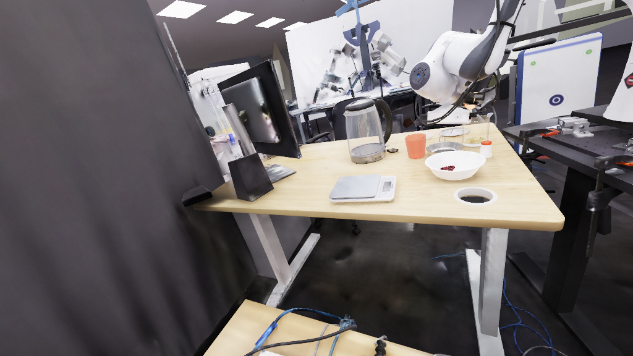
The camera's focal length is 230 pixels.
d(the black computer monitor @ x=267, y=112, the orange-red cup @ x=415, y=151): 583mm
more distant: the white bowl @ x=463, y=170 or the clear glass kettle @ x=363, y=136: the clear glass kettle
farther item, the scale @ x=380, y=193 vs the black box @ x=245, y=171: the black box
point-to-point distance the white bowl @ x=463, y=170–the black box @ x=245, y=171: 721mm
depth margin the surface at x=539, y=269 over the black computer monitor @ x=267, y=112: 210mm
